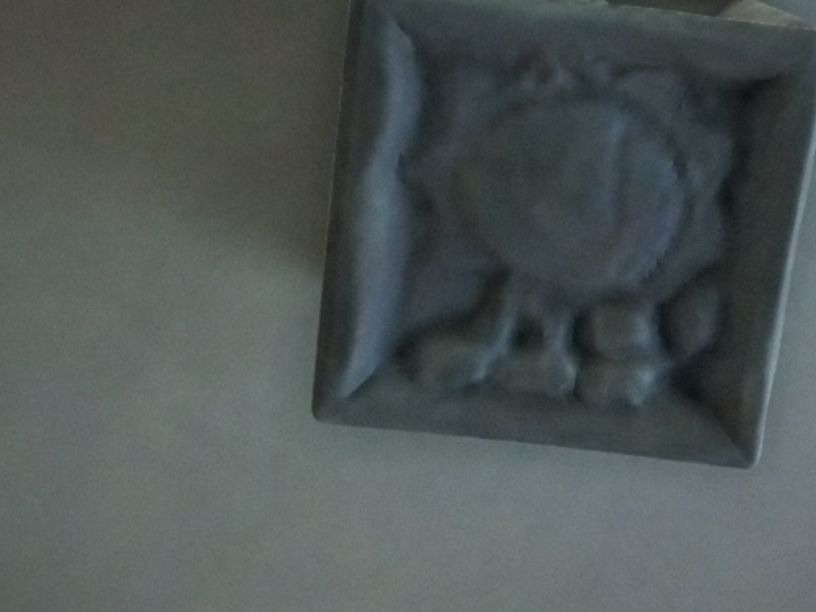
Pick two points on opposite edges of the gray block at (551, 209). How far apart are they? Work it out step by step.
Physical span ~ 5.4 cm
Edge pixels: (331, 185), (798, 236)
Span in pixels = sqrt((798 - 331)**2 + (236 - 185)**2) = 470 px
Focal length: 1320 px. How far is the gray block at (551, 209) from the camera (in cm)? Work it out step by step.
Distance = focal length * physical span / span in pixels = 1320 * 5.4 / 470 = 15.2 cm
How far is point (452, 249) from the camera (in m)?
0.156
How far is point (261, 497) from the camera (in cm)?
21.9
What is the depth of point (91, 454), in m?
0.217
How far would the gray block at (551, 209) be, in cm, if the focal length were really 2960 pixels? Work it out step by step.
Distance = focal length * physical span / span in pixels = 2960 * 5.4 / 470 = 34.0 cm
